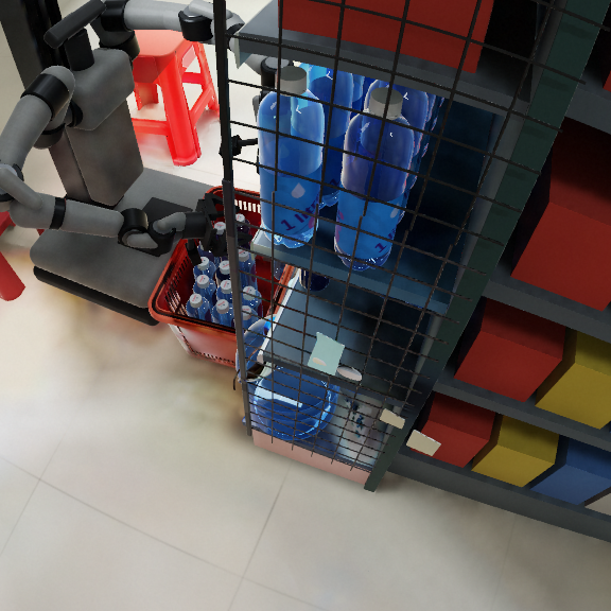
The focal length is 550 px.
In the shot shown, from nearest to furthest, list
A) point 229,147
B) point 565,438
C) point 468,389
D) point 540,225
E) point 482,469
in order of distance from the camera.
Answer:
point 229,147
point 540,225
point 468,389
point 565,438
point 482,469

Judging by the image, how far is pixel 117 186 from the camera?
1391mm

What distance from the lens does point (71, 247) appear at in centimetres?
152.3

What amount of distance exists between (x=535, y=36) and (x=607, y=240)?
0.247 m

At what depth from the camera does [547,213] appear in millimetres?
582

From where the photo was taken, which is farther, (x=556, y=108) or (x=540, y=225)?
(x=540, y=225)

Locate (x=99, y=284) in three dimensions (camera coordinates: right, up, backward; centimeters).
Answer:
(-58.6, 6.6, -148.0)

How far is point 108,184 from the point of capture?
1.355 m

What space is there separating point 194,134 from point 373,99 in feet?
5.266

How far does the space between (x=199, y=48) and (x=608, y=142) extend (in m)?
1.622

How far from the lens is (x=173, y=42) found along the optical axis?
5.577ft

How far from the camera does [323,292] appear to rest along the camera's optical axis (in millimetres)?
1028

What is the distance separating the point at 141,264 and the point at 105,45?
61.3cm

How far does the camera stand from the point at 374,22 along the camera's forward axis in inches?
16.58

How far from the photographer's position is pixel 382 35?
429 mm

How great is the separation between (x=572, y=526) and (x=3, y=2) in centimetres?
190.0

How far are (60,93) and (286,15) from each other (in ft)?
2.402

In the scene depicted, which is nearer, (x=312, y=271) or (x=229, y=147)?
(x=229, y=147)

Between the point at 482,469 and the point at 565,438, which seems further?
the point at 482,469

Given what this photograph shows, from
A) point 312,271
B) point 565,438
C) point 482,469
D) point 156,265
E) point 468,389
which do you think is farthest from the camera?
point 156,265

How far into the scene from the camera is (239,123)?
20.62 inches

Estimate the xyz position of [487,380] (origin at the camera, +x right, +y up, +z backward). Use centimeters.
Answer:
(31.4, -12.5, -89.9)

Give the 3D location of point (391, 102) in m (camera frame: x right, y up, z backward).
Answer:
(0.082, 0.193, -0.491)
